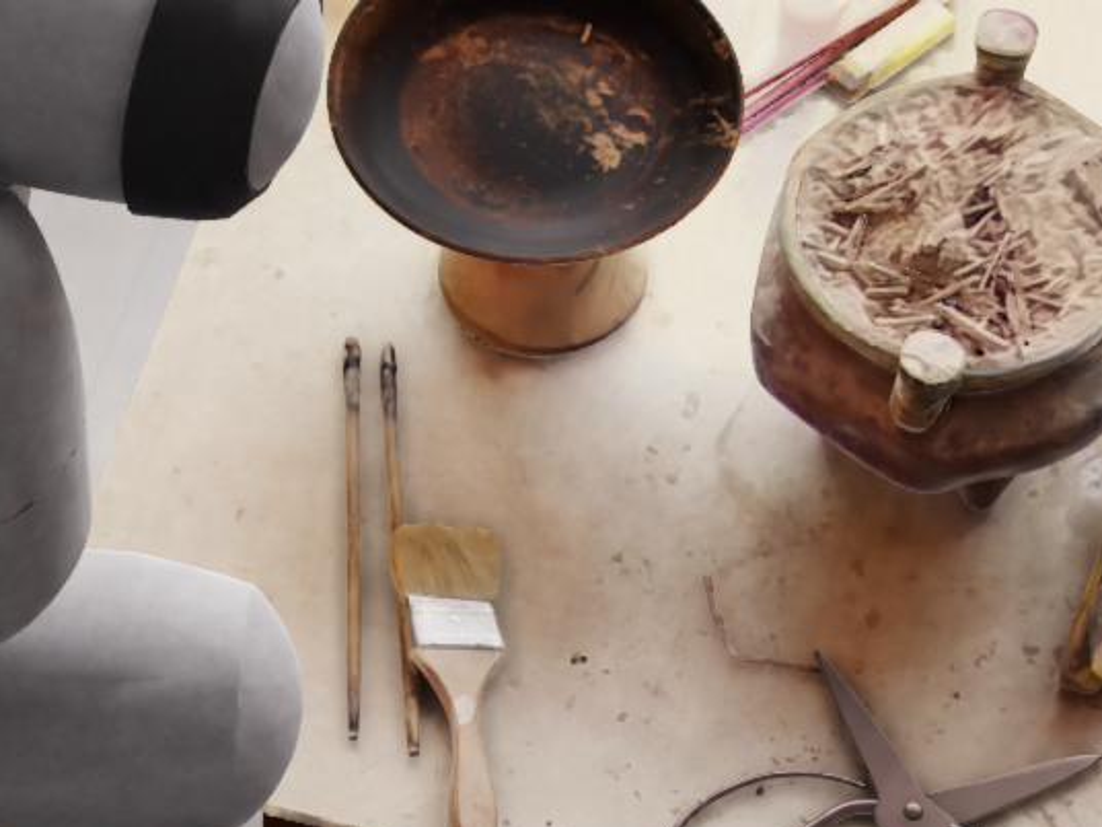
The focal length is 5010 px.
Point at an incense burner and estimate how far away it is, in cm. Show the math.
Pixel: (887, 321)
Edge pixels: (836, 117), (1075, 452)
Span in the image = √((1075 − 836)² + (452 − 117)²) = 412 px
Actual span ≈ 18.8 cm
Depth = focal length × actual span ÷ span in the image = 5010 × 18.8 ÷ 412 = 228.6 cm
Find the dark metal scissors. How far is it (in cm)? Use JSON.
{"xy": [897, 793], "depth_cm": 224.4}
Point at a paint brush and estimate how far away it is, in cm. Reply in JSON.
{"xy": [463, 577], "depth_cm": 229.4}
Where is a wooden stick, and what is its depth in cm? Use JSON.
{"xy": [391, 447], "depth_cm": 233.8}
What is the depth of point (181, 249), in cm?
301.4
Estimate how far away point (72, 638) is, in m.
1.82
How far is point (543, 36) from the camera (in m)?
2.32
